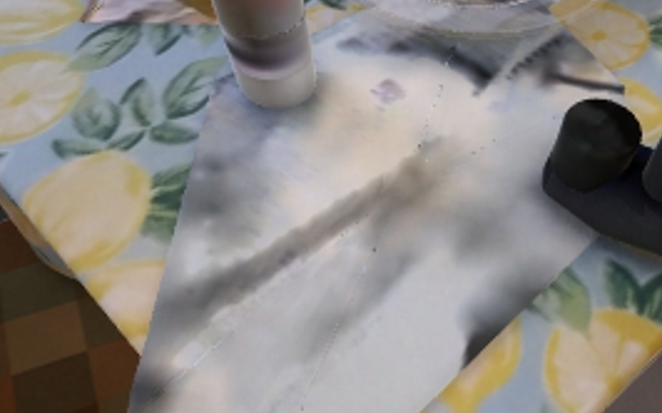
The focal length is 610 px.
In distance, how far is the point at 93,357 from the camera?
0.662 m

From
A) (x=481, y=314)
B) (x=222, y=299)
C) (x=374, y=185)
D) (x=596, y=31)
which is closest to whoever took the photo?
(x=481, y=314)

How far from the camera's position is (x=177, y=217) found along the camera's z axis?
35.6cm

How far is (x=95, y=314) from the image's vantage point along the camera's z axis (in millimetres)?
692

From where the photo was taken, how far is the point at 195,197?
362 mm

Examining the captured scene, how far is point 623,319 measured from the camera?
0.957 ft

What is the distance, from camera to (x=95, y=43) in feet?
1.465

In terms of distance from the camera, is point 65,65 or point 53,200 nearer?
point 53,200

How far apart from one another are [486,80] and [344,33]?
0.102 metres

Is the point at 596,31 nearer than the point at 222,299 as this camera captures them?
No

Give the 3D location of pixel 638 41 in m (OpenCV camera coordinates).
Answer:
(0.217, -0.115, 0.413)

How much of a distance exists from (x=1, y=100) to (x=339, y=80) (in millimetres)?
200

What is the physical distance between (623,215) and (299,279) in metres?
0.171

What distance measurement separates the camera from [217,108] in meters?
0.401

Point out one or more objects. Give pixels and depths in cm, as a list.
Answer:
- white paper [240,374]: 29.7 cm
- glue bottle [252,28]: 35.0 cm

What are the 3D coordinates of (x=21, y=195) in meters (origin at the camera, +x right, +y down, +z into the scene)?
(-0.162, -0.002, 0.377)

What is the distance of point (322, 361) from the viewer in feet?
0.968

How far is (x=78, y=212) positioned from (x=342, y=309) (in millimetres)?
156
